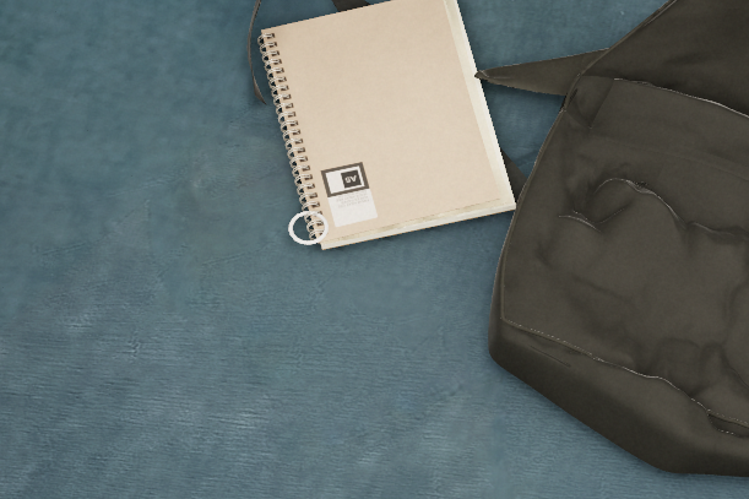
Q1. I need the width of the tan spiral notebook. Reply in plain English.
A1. Close to 0.16 meters.

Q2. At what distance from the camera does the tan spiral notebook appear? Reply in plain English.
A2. I'd estimate 2.38 meters.

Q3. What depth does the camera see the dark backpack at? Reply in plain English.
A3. I'd say 2.35 meters.

